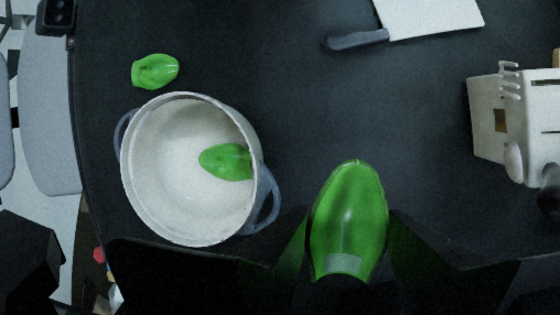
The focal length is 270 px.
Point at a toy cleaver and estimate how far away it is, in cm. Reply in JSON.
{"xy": [394, 9], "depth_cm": 20.2}
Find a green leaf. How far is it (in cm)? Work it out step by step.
Position in the image: (350, 203)
Edges: (307, 220), (388, 221)
Span in the image = sqrt((388 - 307)**2 + (221 - 220)**2) = 81 px
Actual span ~ 3.3 cm
Depth = focal length * actual span / span in the image = 270 * 3.3 / 81 = 11.0 cm
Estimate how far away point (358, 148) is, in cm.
23.4
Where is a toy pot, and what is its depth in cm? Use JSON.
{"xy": [157, 174], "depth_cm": 21.9}
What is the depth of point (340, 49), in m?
0.203
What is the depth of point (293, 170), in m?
0.237
